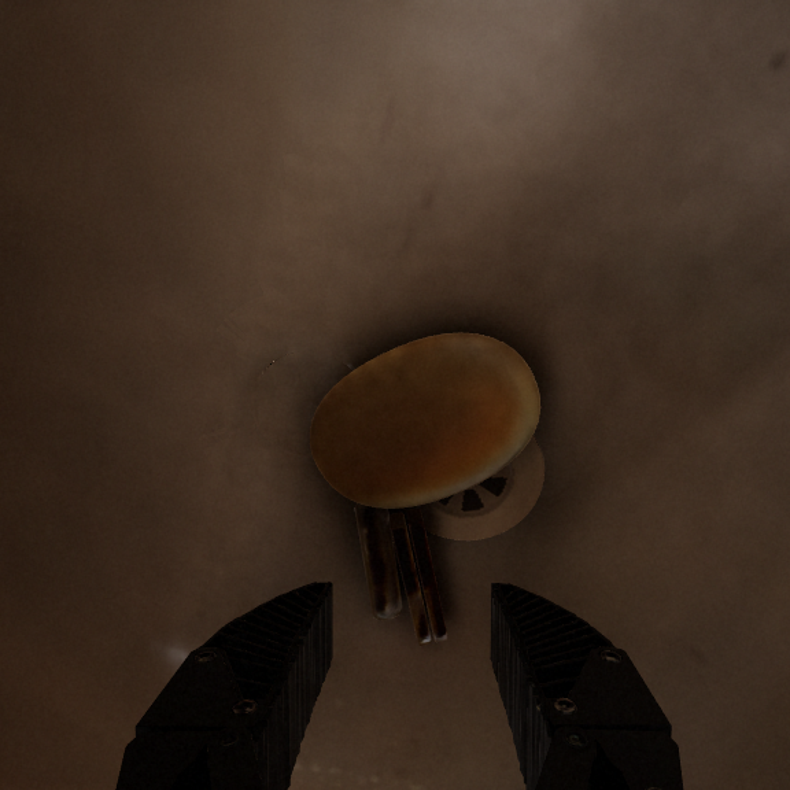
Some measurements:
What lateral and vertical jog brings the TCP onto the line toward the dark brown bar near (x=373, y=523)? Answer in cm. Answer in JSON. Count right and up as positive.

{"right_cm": -1.4, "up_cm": 2.8}

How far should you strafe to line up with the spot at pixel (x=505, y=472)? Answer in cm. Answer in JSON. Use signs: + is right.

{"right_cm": 3.3}

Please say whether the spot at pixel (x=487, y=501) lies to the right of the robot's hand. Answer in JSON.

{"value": true}

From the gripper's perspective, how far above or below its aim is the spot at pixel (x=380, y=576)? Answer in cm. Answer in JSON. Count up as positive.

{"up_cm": 0.6}

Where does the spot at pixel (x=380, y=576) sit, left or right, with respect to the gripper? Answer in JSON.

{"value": "left"}

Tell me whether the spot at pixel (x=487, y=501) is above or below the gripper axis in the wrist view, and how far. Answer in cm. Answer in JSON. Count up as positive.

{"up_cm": 3.4}

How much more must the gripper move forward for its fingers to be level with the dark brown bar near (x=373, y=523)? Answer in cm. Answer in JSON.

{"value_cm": 1.4}

